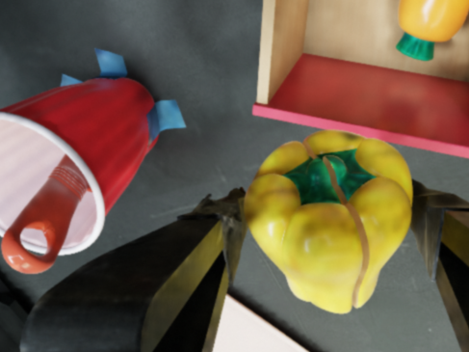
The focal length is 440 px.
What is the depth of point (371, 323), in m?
0.40
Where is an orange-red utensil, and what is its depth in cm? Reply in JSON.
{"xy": [59, 201], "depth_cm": 21.3}
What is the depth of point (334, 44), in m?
0.27
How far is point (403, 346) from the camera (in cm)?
40.4
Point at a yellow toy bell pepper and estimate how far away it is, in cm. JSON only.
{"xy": [282, 207], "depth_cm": 12.3}
